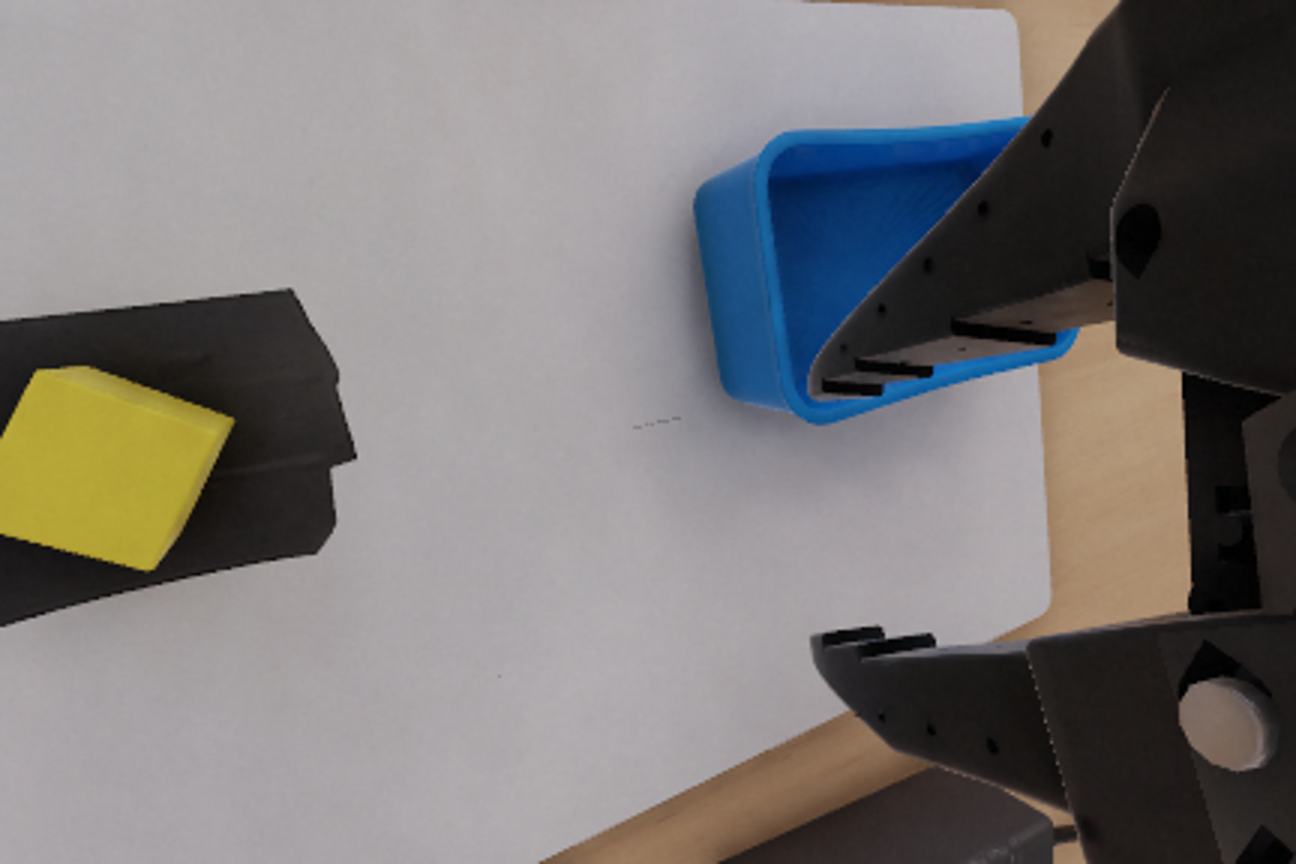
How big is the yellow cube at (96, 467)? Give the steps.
Real span ≈ 3.1 cm
Edge pixels: (67, 551), (128, 381)
Apparent span = √((128 − 67)² + (551 − 381)²) = 181 px
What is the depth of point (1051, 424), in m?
0.26
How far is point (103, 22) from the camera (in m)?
0.13
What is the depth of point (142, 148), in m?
0.13
